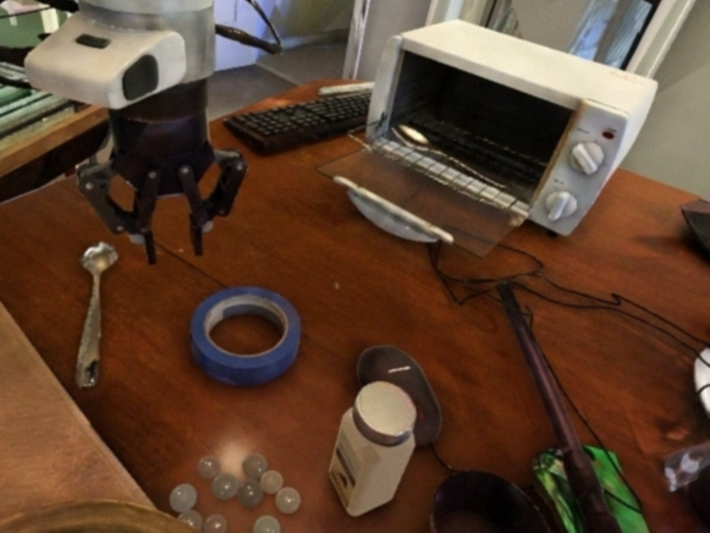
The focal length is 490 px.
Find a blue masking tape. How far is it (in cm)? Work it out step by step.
Pixel: (215, 311)
Endpoints: (190, 336), (300, 336)
Span in the image = 300 - 190 = 110 px
Actual span: about 10.4 cm
Depth = focal length * actual span / span in the image = 490 * 10.4 / 110 = 46.3 cm
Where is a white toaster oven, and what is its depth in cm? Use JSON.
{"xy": [466, 97], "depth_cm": 92.1}
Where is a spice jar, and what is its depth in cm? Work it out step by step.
Pixel: (374, 471)
Endpoints: (333, 454), (399, 480)
Span in the image = sqrt((399 - 333)^2 + (480 - 454)^2) = 71 px
Actual span: about 5.3 cm
Depth = focal length * actual span / span in the image = 490 * 5.3 / 71 = 36.6 cm
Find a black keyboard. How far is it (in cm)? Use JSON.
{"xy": [284, 128], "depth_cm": 84.1}
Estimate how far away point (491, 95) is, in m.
0.890
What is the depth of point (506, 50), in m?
0.756
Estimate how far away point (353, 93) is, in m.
1.050
